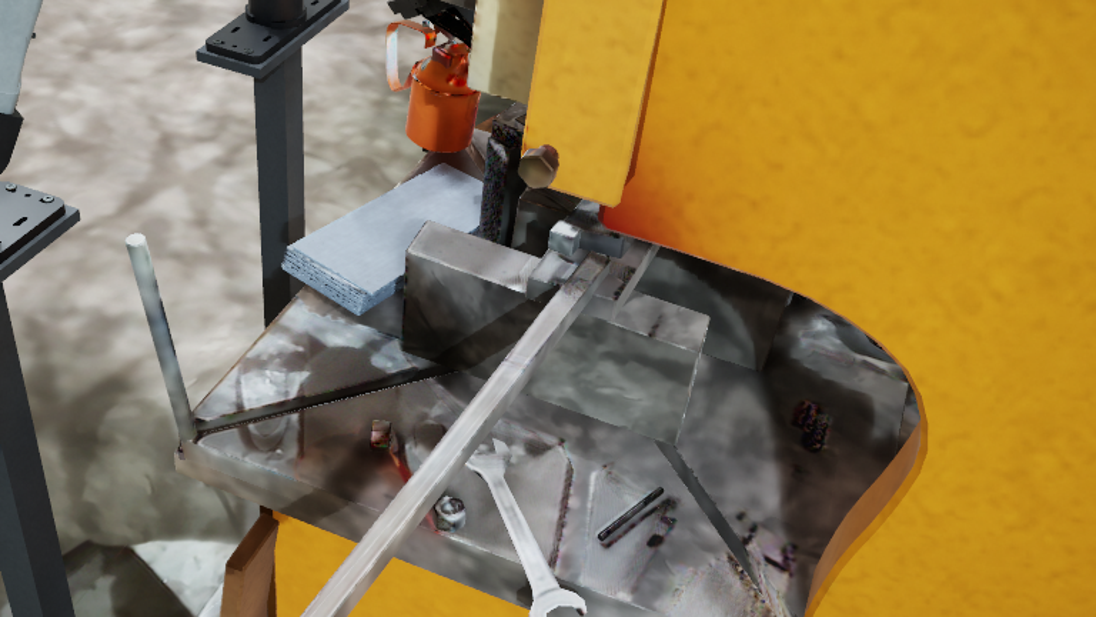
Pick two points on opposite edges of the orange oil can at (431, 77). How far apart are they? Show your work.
True size ~ 13.0 cm
Edge pixels: (419, 22), (449, 152)
Apparent size = sqrt((449 - 419)**2 + (152 - 22)**2) = 133 px
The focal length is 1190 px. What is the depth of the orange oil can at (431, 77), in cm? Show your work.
Distance from the camera = focal length * true size / apparent size = 1190 * 13.0 / 133 = 116.3 cm
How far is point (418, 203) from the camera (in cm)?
110.4
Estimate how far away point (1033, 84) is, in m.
0.559
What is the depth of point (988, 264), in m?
0.619
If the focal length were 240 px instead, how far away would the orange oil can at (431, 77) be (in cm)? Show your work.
Distance from the camera = focal length * true size / apparent size = 240 * 13.0 / 133 = 23.5 cm
